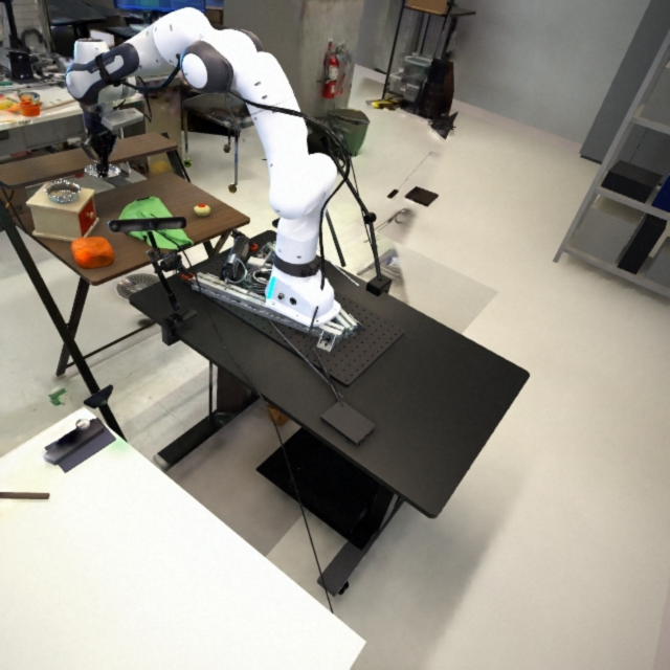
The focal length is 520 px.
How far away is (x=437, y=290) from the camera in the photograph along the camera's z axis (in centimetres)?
299.7

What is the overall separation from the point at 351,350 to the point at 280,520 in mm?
743

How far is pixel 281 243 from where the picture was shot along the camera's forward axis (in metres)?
1.351

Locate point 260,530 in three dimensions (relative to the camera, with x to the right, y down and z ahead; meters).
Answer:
(-0.252, 0.658, 1.760)

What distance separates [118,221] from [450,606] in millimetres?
1497

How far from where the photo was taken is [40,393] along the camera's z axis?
204.3cm

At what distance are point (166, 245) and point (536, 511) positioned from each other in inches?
64.87

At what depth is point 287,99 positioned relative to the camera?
3.812 ft

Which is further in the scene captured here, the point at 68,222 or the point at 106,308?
the point at 106,308

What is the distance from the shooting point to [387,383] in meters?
1.367

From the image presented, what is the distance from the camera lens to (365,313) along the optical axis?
155.7 cm

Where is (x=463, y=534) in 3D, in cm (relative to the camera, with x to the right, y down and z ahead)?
(45.8, 71.2, 186.3)

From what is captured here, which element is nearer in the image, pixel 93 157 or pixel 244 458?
pixel 93 157

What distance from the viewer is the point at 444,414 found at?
131.8 centimetres

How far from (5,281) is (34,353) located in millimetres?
554

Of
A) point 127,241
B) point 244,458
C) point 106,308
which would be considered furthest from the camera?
point 106,308

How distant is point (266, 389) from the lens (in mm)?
1280

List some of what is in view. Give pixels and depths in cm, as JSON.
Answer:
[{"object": "silver pot", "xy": [62, 186], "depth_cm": 161.1}, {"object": "wooden box", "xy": [66, 220], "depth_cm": 157.4}]
